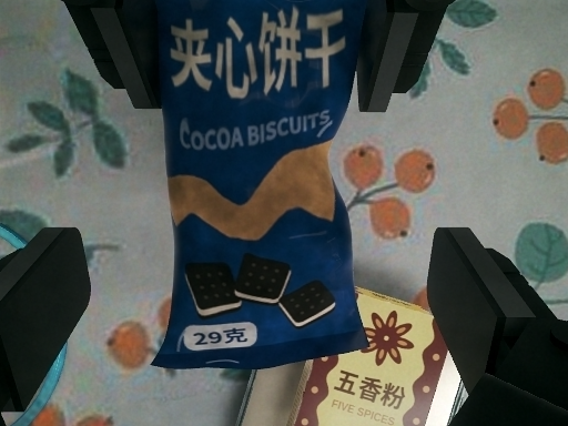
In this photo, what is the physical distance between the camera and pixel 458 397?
252 millimetres

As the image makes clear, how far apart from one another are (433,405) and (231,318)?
15.7cm

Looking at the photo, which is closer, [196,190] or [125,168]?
[196,190]

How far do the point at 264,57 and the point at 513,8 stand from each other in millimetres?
196

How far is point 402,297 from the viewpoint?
0.262 metres

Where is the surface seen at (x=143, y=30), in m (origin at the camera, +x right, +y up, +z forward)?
(-0.033, 0.043, 0.118)

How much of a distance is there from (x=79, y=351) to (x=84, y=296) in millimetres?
160

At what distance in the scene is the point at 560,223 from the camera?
26.1 centimetres

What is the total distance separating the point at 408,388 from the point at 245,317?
0.122 meters

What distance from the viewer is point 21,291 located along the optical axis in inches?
3.63

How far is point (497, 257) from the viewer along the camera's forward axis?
110 mm

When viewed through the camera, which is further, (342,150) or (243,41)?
(342,150)

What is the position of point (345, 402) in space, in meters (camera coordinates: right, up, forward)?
(0.028, -0.085, 0.222)

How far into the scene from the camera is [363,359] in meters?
0.222

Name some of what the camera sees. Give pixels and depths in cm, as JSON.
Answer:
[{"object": "blue snack bag", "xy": [284, 105], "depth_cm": 12.5}]

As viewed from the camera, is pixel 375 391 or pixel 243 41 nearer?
pixel 243 41

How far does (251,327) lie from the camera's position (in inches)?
5.33

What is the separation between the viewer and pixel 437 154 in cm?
26.1
